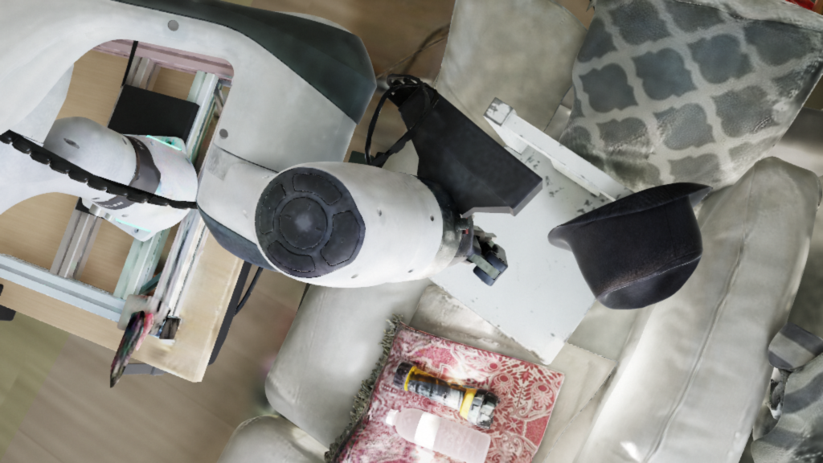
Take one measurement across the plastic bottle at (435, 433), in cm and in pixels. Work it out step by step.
Physical span ≈ 18.6 cm
Edge pixels: (393, 418), (487, 452)
Apparent span = √((487 - 393)² + (452 - 418)²) = 100 px
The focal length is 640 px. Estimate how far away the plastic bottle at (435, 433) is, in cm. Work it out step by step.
Distance from the camera = focal length × physical span / apparent span = 640 × 18.6 / 100 = 119.0 cm
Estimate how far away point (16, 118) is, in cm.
44.8
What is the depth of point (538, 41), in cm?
118.6
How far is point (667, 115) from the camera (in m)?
1.086
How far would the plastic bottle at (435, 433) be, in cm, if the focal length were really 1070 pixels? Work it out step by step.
Distance from the camera = focal length × physical span / apparent span = 1070 × 18.6 / 100 = 199.0 cm
